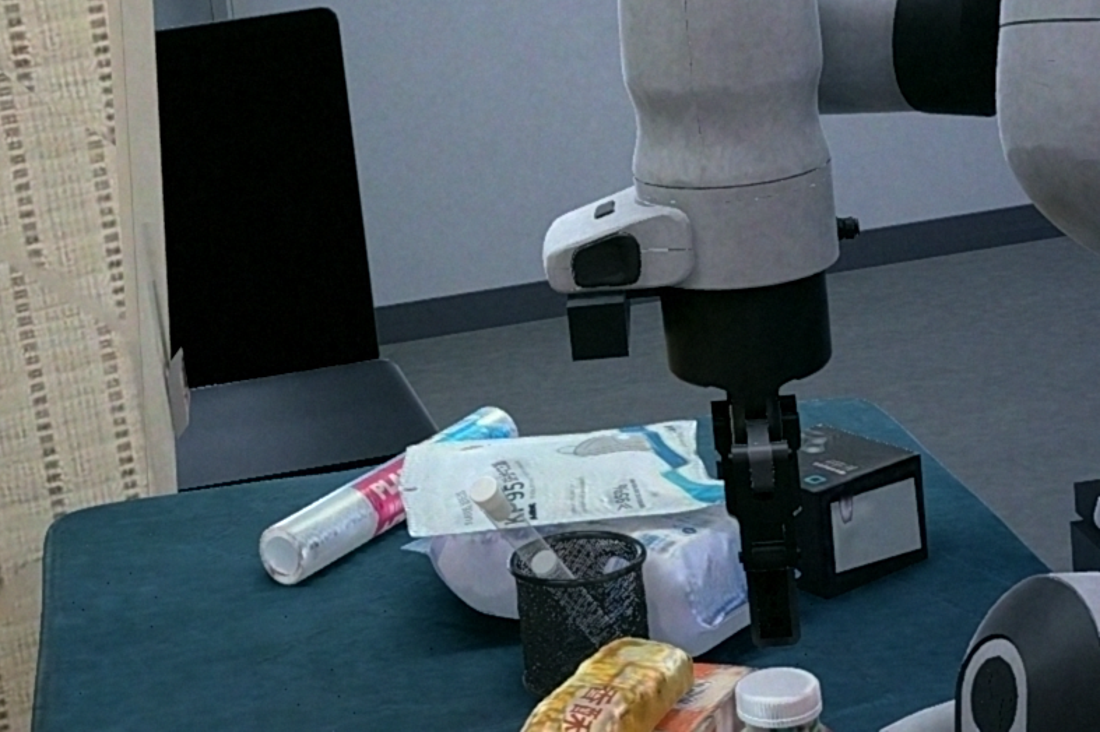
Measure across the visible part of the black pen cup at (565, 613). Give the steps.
Physical size ≈ 8.2 cm
Endpoints: (519, 620), (647, 603)
Apparent size = √((647 − 519)² + (620 − 603)²) = 129 px
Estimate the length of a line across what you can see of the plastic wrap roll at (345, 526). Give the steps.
Physical size ≈ 4.3 cm
Endpoints: (328, 496), (356, 546)
Apparent size = √((356 − 328)² + (546 − 496)²) = 57 px
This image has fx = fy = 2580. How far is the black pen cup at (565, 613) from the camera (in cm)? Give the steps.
Depth = focal length × physical size ÷ apparent size = 2580 × 8.2 ÷ 129 = 164.0 cm
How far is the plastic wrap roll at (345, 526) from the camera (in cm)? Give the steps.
Depth = focal length × physical size ÷ apparent size = 2580 × 4.3 ÷ 57 = 194.6 cm
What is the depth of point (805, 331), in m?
1.14
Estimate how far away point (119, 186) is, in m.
2.18
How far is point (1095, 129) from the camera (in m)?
0.96
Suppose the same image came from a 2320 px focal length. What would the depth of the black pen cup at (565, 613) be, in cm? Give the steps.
Depth = focal length × physical size ÷ apparent size = 2320 × 8.2 ÷ 129 = 147.5 cm
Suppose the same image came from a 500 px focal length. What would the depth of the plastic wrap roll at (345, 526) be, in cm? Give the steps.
Depth = focal length × physical size ÷ apparent size = 500 × 4.3 ÷ 57 = 37.7 cm
